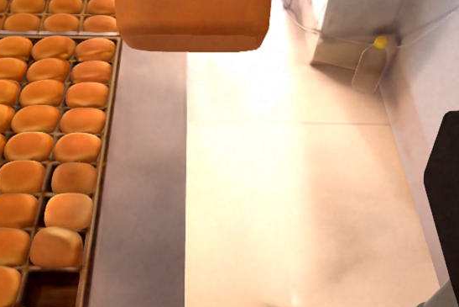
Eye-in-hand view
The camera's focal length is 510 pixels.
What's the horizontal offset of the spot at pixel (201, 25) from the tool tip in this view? 0.2 centimeters to the right
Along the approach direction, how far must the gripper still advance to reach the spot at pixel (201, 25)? 8.1 centimeters
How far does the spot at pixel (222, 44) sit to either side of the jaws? 0.9 centimeters to the right
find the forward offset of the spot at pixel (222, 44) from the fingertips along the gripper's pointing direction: 9.4 centimeters
